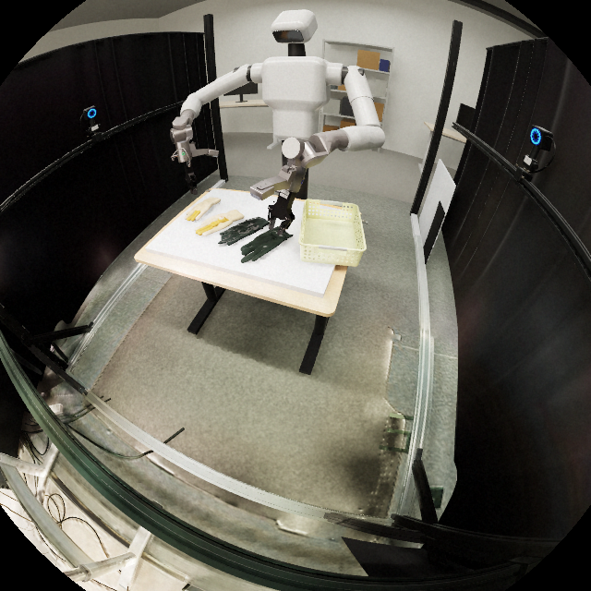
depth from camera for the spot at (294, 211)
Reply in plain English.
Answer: It's 0.991 m away.
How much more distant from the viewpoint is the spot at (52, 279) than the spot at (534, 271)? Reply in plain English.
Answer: That's about 0.368 m.
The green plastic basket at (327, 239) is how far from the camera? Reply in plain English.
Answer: It's about 0.868 m away.
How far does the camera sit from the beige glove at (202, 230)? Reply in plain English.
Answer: About 0.877 m.
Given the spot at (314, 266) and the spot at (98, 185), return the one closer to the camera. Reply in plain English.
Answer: The spot at (314, 266).
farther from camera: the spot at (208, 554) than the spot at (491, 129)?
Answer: No.
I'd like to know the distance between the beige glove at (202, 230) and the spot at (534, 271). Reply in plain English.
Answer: It comes to 1.241 m.
